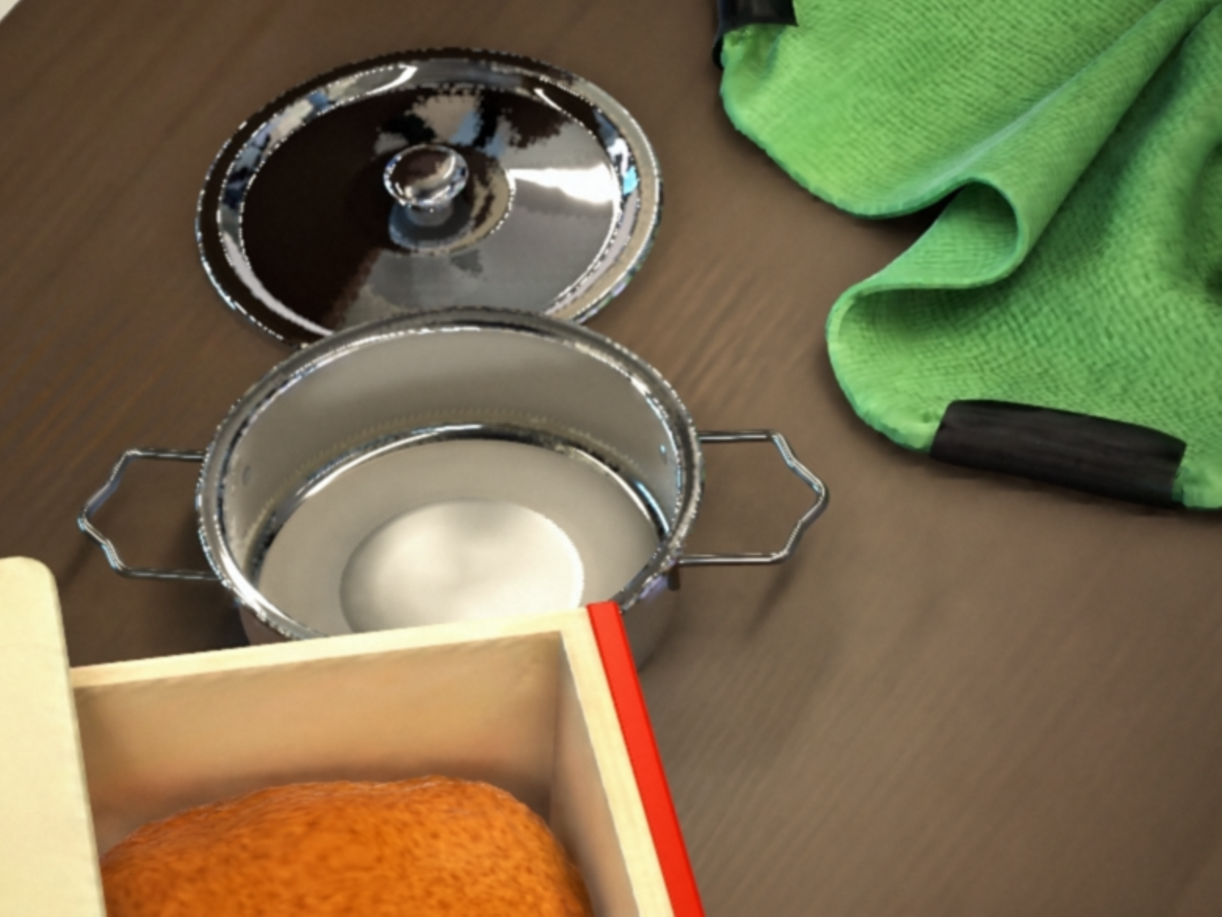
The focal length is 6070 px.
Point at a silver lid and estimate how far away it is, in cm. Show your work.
Position in the image: (354, 152)
Opposite edges: (196, 213), (660, 171)
Size in the image = sqrt((660 - 196)**2 + (213 - 171)**2) = 466 px
Real size ~ 9.8 cm
Distance from the camera = focal length * real size / size in the image = 6070 * 9.8 / 466 = 127.7 cm
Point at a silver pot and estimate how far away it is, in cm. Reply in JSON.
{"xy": [461, 507], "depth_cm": 121.5}
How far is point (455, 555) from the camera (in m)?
1.205
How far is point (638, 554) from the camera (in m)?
1.202
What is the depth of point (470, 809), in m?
1.067
